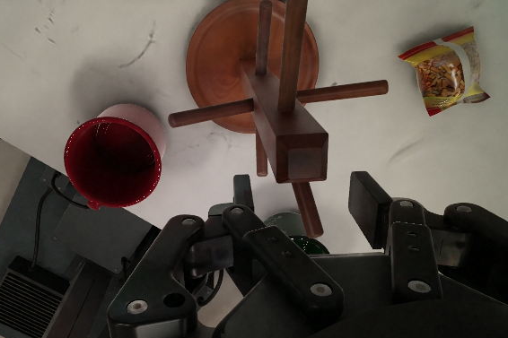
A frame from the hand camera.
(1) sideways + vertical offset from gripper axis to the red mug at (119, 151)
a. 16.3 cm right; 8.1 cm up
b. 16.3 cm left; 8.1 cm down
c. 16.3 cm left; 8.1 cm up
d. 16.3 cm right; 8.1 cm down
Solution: b.
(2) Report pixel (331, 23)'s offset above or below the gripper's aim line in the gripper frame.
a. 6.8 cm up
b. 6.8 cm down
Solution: a.
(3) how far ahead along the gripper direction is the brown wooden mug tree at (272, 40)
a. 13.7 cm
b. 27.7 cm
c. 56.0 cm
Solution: b.
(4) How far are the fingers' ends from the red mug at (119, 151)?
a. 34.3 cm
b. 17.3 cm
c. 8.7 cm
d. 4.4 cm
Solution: a.
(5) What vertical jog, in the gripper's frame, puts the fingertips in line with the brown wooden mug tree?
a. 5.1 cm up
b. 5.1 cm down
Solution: a.
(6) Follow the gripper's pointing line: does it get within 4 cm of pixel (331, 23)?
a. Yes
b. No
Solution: b.
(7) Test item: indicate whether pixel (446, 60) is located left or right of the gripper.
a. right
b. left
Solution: a.
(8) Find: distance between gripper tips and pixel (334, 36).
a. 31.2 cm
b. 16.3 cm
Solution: a.
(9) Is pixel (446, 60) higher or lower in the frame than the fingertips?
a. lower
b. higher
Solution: b.
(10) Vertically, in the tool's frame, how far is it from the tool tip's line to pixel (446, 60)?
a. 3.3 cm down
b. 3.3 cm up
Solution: b.
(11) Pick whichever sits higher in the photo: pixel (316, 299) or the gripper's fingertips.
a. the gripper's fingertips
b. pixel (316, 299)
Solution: a.
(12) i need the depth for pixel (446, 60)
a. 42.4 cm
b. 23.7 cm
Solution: a.
